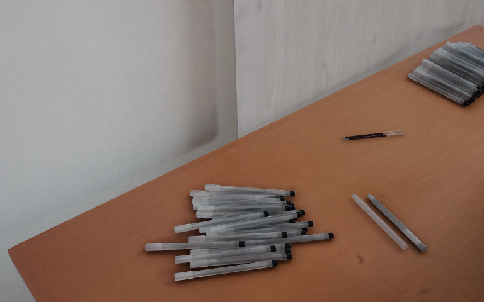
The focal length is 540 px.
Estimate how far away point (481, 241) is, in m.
0.811
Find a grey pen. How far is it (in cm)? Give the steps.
Pixel: (222, 238)
Edges: (188, 239), (287, 234)
Size in the image = √((287 − 188)² + (239 − 234)²) = 99 px
Actual size ≈ 14.5 cm
Depth = focal length × actual size ÷ size in the image = 540 × 14.5 ÷ 99 = 79.1 cm
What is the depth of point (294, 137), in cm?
101.1
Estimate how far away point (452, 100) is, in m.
1.109
